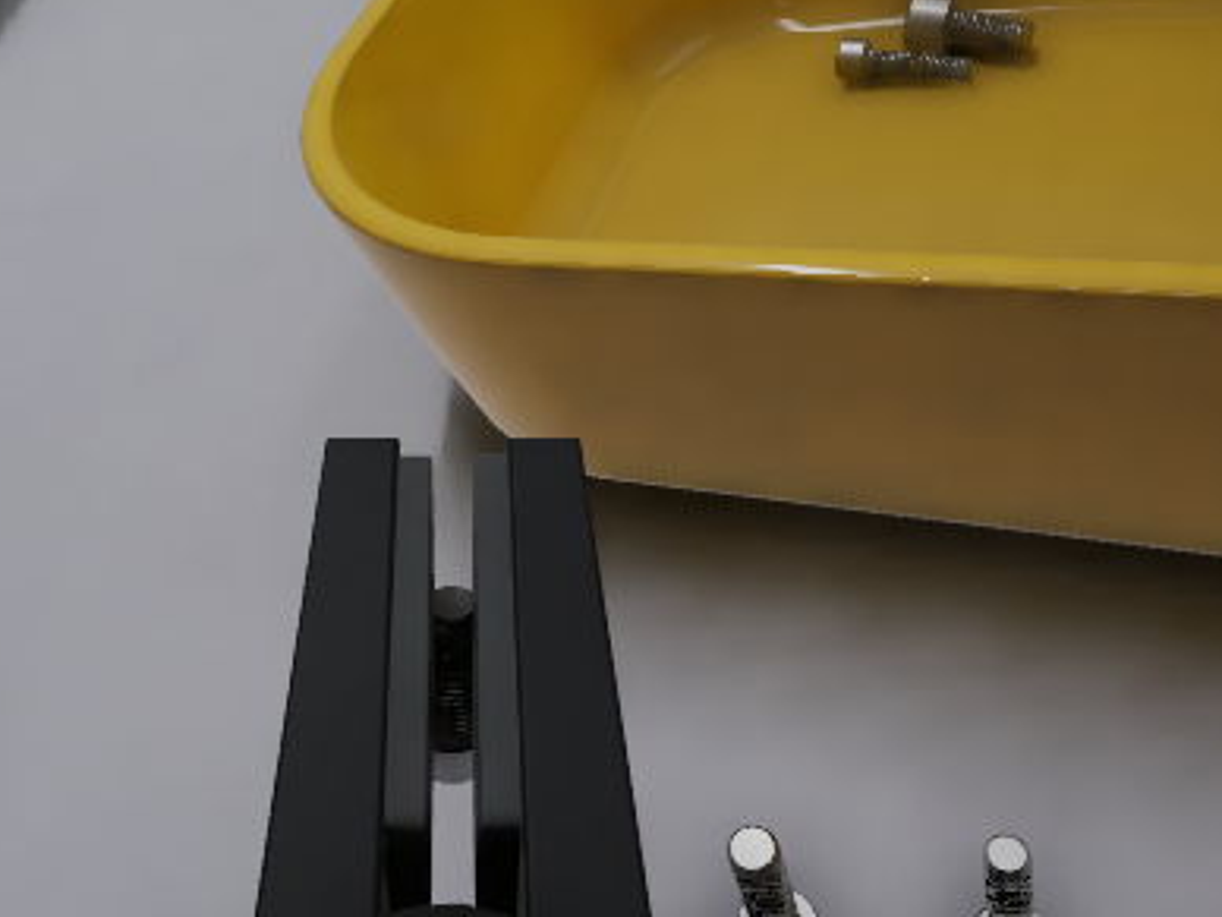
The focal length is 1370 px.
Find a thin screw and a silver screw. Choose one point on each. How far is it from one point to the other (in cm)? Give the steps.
Thin screw: pixel (861, 51), depth ≈ 27.9 cm
Silver screw: pixel (924, 33), depth ≈ 27.7 cm
Difference in the image plane ≈ 1.3 cm
Depth difference = 27.9 - 27.7 = 0.2 cm
Distance = √(difference in the image plane² + depth difference²) = √(1.3² + 0.2²) = 1.3 cm
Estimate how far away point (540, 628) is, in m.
0.109
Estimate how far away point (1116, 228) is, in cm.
23.4
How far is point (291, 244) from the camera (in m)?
0.310
